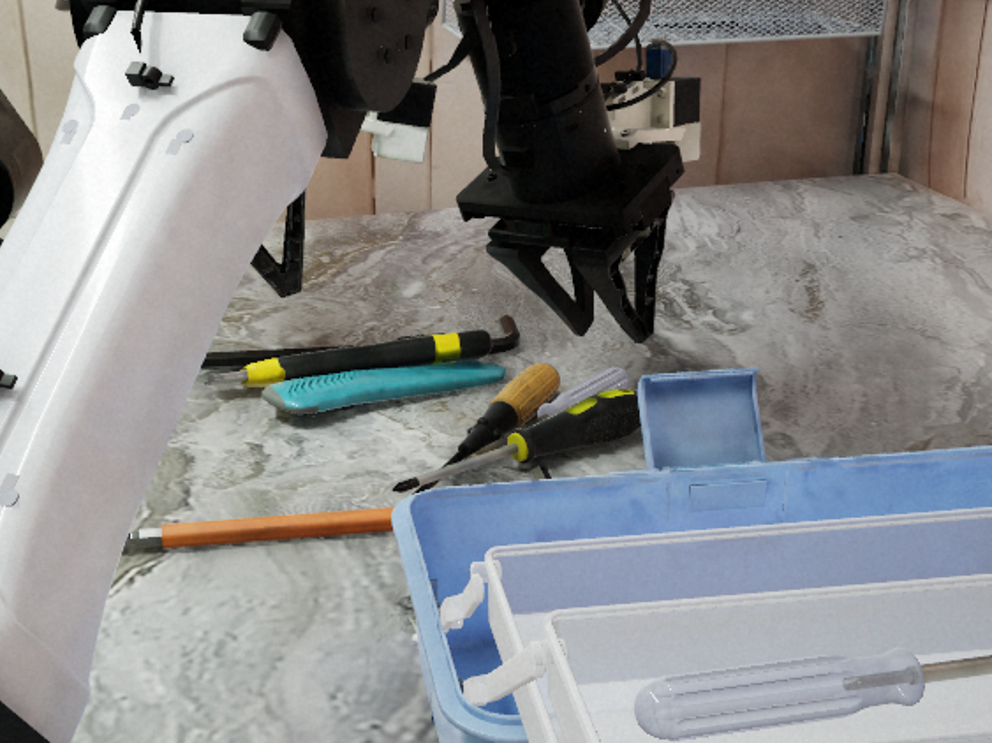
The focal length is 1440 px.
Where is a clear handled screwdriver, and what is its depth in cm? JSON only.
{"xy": [864, 676], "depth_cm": 35.4}
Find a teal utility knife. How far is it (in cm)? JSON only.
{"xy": [302, 393], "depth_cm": 78.0}
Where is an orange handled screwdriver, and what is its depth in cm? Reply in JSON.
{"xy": [545, 379], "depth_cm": 78.2}
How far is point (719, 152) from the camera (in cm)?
128.1
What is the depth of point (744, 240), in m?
1.06
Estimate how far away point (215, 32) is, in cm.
39.1
